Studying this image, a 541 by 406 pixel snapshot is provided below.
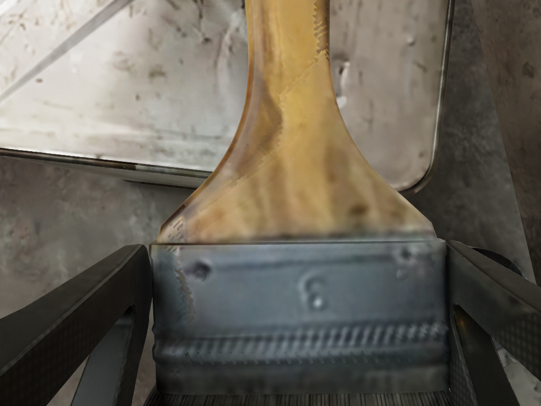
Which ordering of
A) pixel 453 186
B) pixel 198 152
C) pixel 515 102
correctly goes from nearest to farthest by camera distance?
pixel 198 152, pixel 515 102, pixel 453 186

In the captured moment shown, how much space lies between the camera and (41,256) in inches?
17.77

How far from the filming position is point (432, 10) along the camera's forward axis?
188mm

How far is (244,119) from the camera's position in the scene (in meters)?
0.094

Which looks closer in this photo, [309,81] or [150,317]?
[309,81]

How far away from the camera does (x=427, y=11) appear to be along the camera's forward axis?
0.188 m

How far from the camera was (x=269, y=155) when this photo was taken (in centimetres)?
9.3

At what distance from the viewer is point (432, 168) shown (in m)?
0.186

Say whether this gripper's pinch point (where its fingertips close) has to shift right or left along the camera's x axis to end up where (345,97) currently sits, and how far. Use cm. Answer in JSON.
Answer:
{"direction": "right", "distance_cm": 2.7}

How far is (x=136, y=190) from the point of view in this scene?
0.450m

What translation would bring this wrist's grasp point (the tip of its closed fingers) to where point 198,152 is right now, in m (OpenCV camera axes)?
(-0.036, -0.036, 0.084)

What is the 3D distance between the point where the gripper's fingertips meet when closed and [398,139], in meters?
0.106

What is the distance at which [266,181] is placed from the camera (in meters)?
0.092

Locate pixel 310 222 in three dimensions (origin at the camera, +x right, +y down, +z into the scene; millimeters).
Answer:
(9, 4, 92)

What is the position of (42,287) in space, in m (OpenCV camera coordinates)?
(-0.238, 0.088, 0.451)

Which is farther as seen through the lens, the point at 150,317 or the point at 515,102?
the point at 150,317

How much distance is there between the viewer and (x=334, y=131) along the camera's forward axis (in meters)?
0.093

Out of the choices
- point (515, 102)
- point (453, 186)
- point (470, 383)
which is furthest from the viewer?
point (453, 186)

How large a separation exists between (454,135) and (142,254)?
1.370 feet

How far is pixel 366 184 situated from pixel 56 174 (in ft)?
1.428

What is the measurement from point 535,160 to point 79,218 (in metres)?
0.450

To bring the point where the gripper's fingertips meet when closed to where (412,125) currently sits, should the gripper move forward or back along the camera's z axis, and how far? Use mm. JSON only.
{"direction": "forward", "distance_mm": 83}

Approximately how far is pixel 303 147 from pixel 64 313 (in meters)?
0.055

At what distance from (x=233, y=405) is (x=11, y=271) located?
44.6 cm

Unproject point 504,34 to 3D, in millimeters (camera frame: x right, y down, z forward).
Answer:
(218, -157, 403)

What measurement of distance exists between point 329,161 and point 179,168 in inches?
4.29
